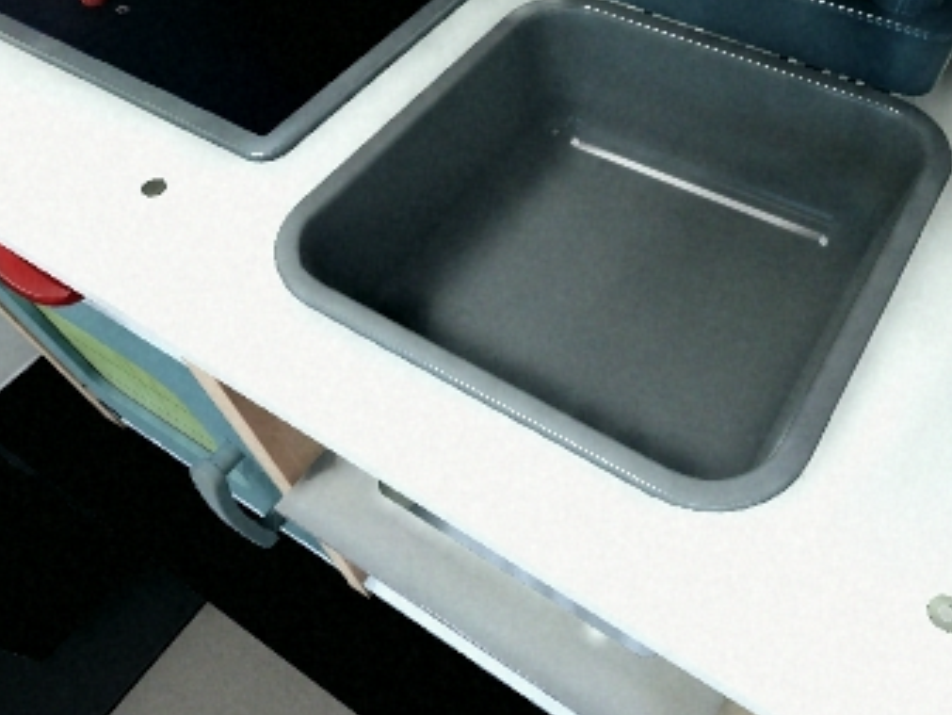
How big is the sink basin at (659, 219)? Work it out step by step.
Physical span ≈ 16.2 cm
Edge pixels: (401, 110), (866, 343)
Span in pixels = √((866 − 401)² + (343 − 110)²) = 520 px
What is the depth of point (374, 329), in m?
0.195
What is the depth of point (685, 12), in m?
0.266
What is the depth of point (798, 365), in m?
0.245
